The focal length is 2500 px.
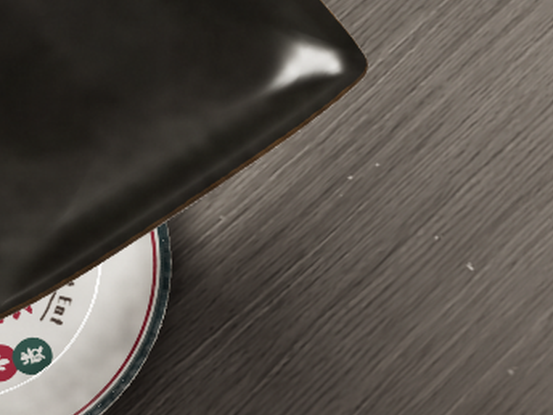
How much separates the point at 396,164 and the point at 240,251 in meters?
0.090

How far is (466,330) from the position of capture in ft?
3.948

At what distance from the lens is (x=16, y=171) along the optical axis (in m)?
0.997

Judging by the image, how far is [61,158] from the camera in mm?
1002

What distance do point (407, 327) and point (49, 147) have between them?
264 mm

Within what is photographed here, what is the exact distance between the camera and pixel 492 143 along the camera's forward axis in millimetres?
1239

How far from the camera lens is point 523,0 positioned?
1.268 metres

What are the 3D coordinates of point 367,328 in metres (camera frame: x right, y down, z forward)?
(0.043, 0.058, 1.202)

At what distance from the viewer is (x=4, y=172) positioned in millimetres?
996

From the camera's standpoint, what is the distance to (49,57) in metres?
1.024

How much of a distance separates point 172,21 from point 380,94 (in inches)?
9.06

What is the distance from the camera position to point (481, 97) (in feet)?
4.094

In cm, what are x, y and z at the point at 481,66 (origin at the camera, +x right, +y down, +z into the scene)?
(10.2, -7.0, 125.4)

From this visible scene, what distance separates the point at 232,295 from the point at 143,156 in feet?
0.697
